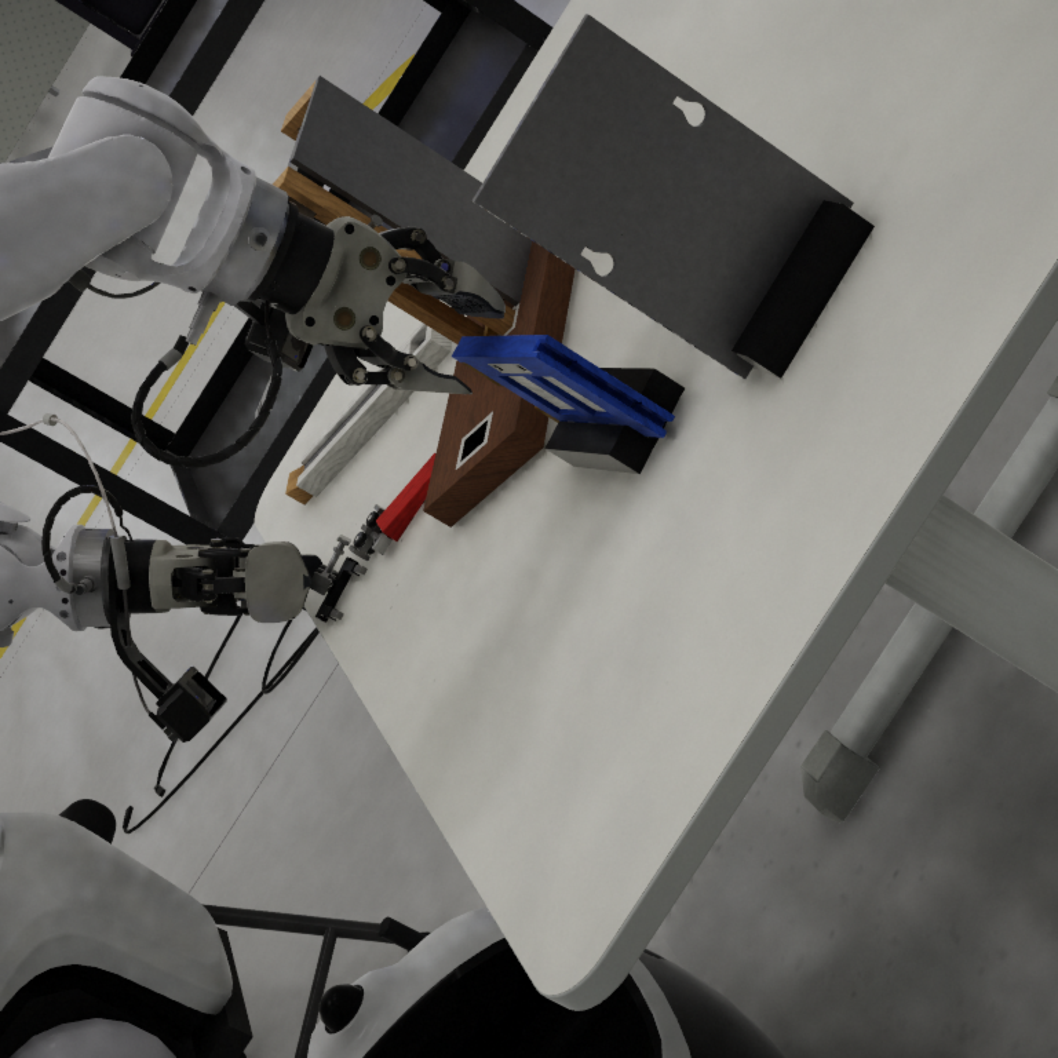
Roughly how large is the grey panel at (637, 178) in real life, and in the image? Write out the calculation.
True size ≈ 17.5 cm
Opposite edges: (529, 107), (779, 271)
Apparent size = sqrt((779 - 529)^2 + (271 - 107)^2) = 299 px
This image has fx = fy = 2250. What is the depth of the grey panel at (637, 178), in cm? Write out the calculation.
Distance from the camera = focal length * true size / apparent size = 2250 * 17.5 / 299 = 131.7 cm
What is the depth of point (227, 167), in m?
1.300
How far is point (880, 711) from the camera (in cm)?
210.5
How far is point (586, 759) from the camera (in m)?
1.230
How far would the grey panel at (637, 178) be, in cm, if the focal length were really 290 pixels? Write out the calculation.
Distance from the camera = focal length * true size / apparent size = 290 * 17.5 / 299 = 17.0 cm
